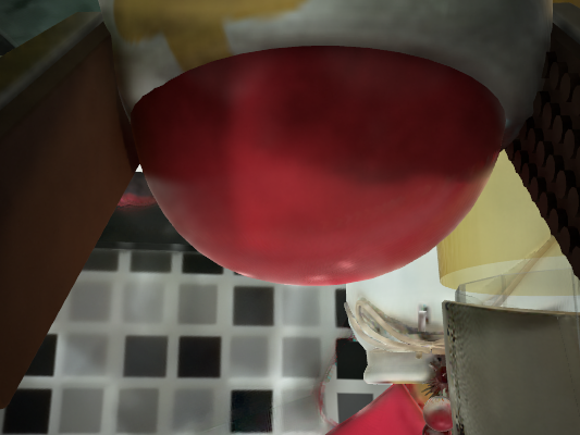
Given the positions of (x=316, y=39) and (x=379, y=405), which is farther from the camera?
(x=379, y=405)

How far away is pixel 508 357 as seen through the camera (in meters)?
0.15

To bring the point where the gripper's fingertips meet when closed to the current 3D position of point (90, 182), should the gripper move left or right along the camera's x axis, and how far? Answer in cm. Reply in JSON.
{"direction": "left", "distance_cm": 2.7}

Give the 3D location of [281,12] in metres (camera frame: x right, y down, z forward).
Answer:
(-0.001, -0.021, 0.067)

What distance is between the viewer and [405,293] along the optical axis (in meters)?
0.28

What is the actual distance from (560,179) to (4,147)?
0.184 ft

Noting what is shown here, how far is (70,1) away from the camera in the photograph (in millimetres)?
205

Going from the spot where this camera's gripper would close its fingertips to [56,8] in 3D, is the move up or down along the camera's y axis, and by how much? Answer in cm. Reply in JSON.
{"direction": "up", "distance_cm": 4.5}

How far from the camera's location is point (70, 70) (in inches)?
2.82

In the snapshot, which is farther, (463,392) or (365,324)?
(365,324)

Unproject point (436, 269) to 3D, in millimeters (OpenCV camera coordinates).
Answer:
(62, 22, 280)

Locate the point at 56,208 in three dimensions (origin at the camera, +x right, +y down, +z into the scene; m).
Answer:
(-0.023, -0.001, 0.067)

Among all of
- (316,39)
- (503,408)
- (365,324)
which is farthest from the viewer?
(365,324)

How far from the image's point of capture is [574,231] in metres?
0.07

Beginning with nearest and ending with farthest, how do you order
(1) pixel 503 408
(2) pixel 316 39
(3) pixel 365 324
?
1. (2) pixel 316 39
2. (1) pixel 503 408
3. (3) pixel 365 324

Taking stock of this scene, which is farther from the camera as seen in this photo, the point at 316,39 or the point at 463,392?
the point at 463,392

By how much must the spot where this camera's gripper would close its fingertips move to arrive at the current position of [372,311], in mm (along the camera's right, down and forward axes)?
(32, 62, 195)

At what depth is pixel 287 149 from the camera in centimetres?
7.2

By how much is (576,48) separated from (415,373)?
227 mm

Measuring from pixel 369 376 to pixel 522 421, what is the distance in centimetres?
16.9

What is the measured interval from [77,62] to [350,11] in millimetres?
31

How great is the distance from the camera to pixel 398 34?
0.221ft

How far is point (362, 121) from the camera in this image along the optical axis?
7.0 centimetres

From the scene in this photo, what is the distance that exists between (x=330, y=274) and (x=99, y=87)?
37 millimetres

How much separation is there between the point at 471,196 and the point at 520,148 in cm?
1.3

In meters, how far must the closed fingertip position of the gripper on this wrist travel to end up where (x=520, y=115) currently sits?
0.03

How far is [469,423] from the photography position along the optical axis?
153 mm
